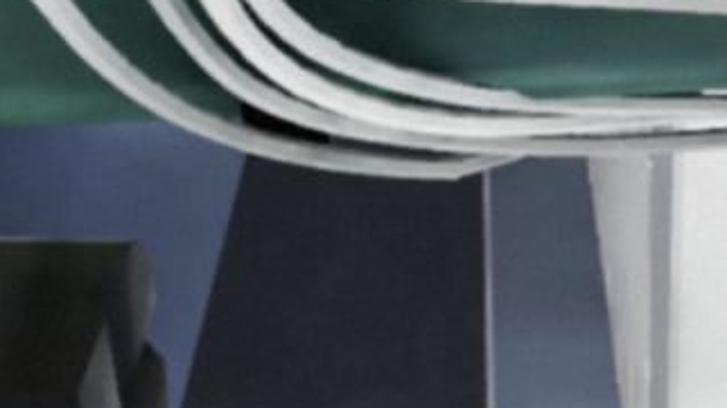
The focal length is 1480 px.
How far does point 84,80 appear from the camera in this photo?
24.5 centimetres

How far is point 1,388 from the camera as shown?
0.243ft

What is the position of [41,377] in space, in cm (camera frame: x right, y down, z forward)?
(-1.6, 0.9, 7.5)

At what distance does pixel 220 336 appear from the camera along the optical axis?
2.383ft

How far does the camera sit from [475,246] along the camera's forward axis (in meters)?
0.775

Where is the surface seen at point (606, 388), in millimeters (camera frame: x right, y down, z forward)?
(197, 150, 1192)

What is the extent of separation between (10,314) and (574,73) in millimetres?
170

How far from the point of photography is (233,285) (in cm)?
76.5

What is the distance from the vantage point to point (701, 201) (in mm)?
459

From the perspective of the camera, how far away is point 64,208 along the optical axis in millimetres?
1133

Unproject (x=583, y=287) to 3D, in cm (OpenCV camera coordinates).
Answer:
(17.1, 6.5, 114.2)

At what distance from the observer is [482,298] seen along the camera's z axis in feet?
2.409

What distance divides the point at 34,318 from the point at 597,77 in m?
0.171

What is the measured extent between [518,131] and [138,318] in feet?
0.545

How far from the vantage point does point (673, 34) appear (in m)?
0.234

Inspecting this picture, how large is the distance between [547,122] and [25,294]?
0.175 metres

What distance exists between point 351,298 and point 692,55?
517 millimetres
